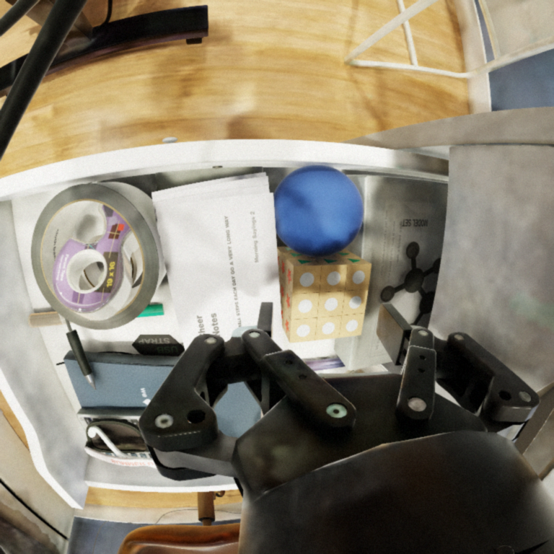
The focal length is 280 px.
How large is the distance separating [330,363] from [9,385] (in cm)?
29.5

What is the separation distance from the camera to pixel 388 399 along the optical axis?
8.3 cm

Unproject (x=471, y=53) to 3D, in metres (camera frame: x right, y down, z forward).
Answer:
(0.702, -0.809, 0.611)

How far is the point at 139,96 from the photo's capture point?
543 mm

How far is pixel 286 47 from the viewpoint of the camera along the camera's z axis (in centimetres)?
57.2

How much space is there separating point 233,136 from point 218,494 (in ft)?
4.59

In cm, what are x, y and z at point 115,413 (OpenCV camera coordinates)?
(-14.7, 12.5, 20.7)

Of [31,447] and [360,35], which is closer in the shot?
[31,447]

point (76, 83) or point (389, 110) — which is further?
point (389, 110)

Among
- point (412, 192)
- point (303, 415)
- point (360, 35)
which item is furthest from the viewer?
point (360, 35)

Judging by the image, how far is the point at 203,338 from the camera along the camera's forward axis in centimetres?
11.6

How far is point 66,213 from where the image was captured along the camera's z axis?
153 mm

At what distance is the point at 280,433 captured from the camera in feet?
0.23

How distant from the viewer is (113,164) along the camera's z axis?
0.13 meters

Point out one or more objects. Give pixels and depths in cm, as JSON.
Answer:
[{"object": "purple tape dispenser", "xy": [66, 291], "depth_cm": 14.1}, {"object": "black pen", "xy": [84, 368], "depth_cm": 18.7}, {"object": "folded black sunglasses", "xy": [111, 431], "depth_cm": 20.3}, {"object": "blue ball", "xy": [325, 194], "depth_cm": 16.0}]

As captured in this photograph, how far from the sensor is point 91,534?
2.626ft

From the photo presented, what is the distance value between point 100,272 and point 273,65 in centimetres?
67.8

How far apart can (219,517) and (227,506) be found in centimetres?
7.9
